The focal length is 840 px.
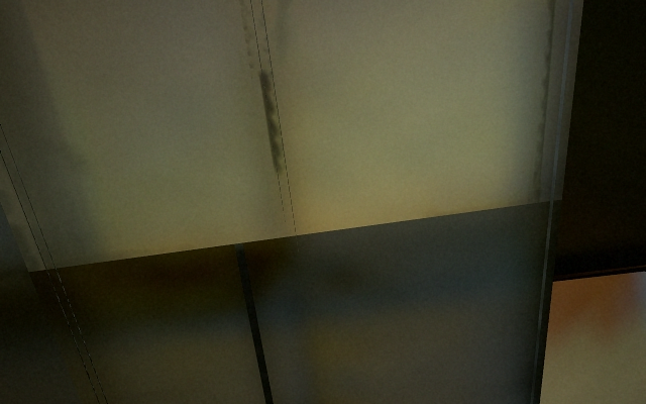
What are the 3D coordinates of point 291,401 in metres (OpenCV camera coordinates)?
(-0.093, 0.582, 2.464)

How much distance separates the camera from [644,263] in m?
3.341

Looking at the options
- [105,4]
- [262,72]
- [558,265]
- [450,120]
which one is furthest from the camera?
[558,265]

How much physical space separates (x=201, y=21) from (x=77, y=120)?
36.0cm

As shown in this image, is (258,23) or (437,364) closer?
(258,23)

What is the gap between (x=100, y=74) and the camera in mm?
1771

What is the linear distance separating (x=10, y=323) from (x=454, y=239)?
3.799 feet

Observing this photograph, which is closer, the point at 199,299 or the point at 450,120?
the point at 450,120

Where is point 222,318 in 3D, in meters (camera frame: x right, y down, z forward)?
(-0.266, 0.309, 2.234)

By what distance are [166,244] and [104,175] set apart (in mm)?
246

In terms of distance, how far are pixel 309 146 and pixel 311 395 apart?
2.833 feet

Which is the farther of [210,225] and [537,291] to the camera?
[537,291]

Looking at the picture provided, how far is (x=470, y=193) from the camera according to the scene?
2.070 meters

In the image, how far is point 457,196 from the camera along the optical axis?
6.795 ft

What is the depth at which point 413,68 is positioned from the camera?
184.3 cm

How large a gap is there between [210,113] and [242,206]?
10.53 inches

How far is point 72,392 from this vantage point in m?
2.341

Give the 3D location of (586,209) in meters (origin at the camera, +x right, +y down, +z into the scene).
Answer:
(0.985, 0.028, 3.149)

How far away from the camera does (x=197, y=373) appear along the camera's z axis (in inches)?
92.48

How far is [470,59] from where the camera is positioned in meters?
1.845

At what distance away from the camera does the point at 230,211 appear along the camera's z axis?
202.4cm

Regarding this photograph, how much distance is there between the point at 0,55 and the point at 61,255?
53.9cm

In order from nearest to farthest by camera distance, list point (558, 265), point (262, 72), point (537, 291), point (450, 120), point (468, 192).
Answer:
1. point (262, 72)
2. point (450, 120)
3. point (468, 192)
4. point (537, 291)
5. point (558, 265)
